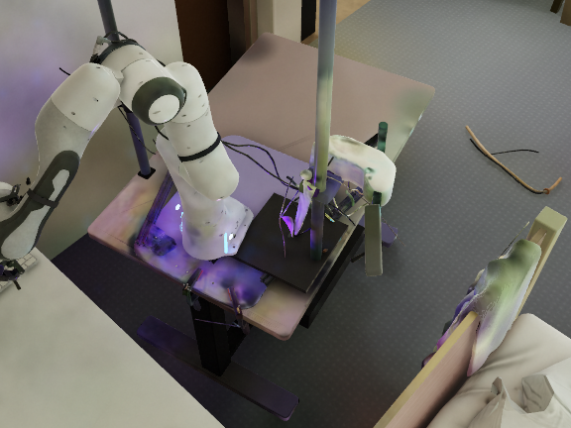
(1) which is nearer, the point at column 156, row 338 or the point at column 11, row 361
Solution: the point at column 11, row 361
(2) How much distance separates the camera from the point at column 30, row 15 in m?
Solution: ~2.12 metres
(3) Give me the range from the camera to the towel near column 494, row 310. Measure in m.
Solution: ~1.59 metres
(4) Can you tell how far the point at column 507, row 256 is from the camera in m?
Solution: ~1.71 metres
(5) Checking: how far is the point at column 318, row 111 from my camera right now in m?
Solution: ~1.45 metres
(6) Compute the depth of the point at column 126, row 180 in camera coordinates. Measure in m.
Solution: ~2.93 metres
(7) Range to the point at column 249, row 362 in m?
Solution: ~2.56 metres
